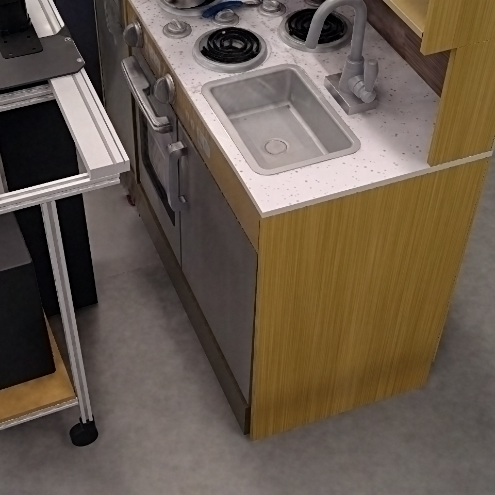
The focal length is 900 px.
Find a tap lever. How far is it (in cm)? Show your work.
Location: (369, 78)
Opposite edges: (371, 58), (371, 91)
Apparent span = 91 − 58 = 33 px
Real span ≈ 5.5 cm
Depth = focal length × real span ÷ apparent span = 900 × 5.5 ÷ 33 = 150.0 cm
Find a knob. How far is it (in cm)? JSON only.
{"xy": [132, 34], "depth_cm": 176.0}
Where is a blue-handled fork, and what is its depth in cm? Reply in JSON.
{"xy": [232, 3], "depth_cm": 169.7}
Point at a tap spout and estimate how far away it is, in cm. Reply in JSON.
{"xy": [356, 43], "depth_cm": 142.8}
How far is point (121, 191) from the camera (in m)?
2.288
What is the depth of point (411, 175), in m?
1.375
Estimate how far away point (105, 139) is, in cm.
134.9
